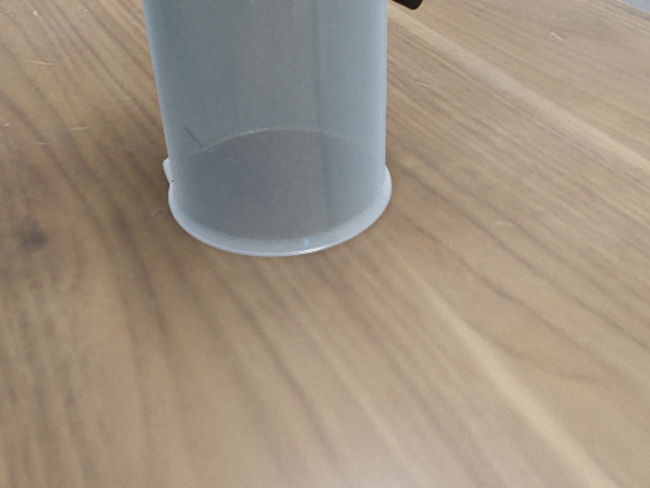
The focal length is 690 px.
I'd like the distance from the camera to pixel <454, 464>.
about 15.5 centimetres
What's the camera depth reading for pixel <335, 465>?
about 15.6 centimetres
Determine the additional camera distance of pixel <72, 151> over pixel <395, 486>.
about 10.9 centimetres
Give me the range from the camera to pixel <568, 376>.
about 17.4 centimetres
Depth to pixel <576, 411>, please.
about 16.5 centimetres
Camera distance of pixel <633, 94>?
about 28.6 centimetres
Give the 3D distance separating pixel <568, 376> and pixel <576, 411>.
about 1.1 centimetres
